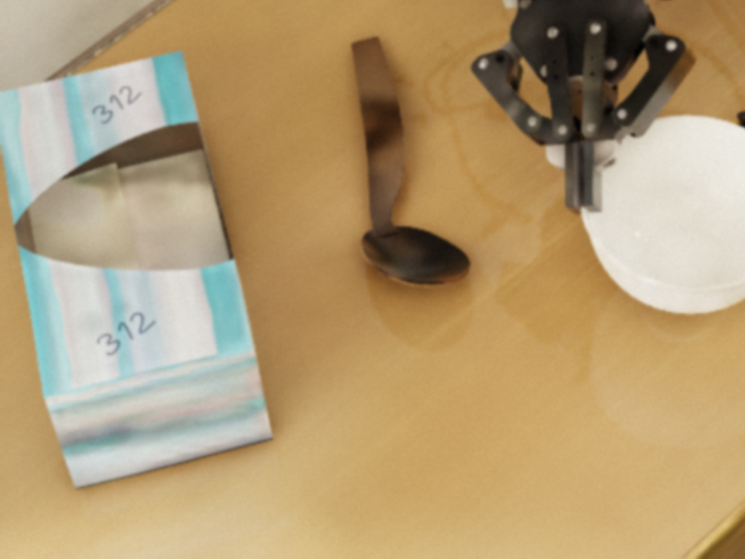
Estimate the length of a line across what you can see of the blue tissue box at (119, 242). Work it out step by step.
Physical span: about 24.4 cm
Endpoints: (81, 74), (171, 465)
Apparent span = sqrt((171 - 81)^2 + (465 - 74)^2) = 401 px
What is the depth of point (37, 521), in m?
1.487
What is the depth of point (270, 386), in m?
1.528
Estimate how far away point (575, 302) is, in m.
1.546
